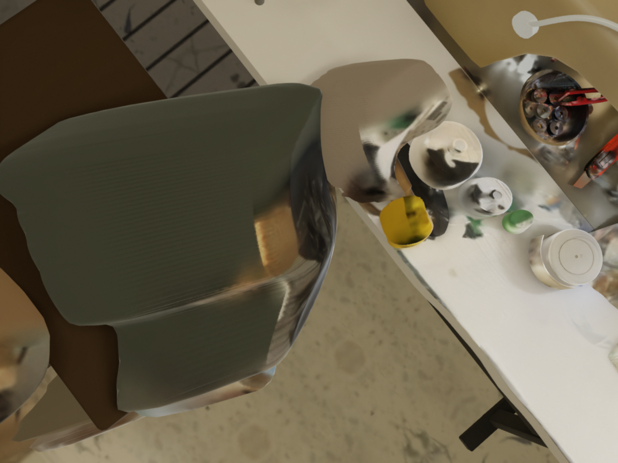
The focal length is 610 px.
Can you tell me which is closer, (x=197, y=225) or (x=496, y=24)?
(x=197, y=225)

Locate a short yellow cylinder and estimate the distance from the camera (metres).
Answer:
(412, 215), 0.746 metres

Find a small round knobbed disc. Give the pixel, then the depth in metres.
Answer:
(484, 192), 0.824 metres

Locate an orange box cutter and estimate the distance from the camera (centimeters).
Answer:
[601,158], 89.0 centimeters

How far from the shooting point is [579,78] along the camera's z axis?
0.922m

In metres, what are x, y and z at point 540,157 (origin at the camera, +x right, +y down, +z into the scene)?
(0.342, -0.108, 0.895)

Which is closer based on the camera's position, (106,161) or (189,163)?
(189,163)

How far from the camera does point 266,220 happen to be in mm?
722

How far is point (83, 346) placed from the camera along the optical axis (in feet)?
3.195

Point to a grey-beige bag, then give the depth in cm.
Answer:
(407,110), 79.3 cm

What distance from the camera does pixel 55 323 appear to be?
3.201 ft

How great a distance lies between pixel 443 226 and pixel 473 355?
1.970 feet

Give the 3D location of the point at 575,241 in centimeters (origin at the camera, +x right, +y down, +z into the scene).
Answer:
(36.9, 1.4, 84.1)

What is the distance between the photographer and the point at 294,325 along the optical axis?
783mm

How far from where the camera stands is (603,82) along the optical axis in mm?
727

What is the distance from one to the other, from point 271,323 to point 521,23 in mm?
492

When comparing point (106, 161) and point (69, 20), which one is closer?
point (106, 161)

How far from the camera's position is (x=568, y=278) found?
83.3 centimetres

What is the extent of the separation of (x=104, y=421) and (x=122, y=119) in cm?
47.4

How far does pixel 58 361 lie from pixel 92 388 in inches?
2.79

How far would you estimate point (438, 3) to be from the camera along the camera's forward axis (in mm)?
885
